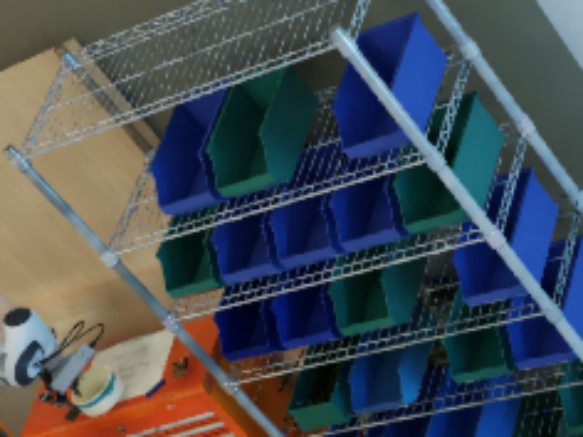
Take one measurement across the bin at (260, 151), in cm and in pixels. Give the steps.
True size ≈ 19.8 cm
Opposite edges: (220, 116), (303, 149)
Size in pixels = sqrt((303 - 220)^2 + (149 - 116)^2) = 89 px
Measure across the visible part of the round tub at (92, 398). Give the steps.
True size ≈ 12.8 cm
Opposite edges: (79, 409), (116, 372)
Size in pixels = sqrt((116 - 79)^2 + (409 - 372)^2) = 52 px
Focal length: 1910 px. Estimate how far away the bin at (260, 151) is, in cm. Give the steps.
Depth = focal length * true size / size in pixels = 1910 * 19.8 / 89 = 424.9 cm
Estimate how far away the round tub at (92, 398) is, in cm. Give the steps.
Depth = focal length * true size / size in pixels = 1910 * 12.8 / 52 = 470.2 cm
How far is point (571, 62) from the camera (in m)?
3.987
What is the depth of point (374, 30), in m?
3.890
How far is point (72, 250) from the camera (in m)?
4.807
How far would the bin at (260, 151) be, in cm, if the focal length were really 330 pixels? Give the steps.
Depth = focal length * true size / size in pixels = 330 * 19.8 / 89 = 73.4 cm
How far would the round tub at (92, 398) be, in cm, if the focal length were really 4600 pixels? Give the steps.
Depth = focal length * true size / size in pixels = 4600 * 12.8 / 52 = 1132.3 cm
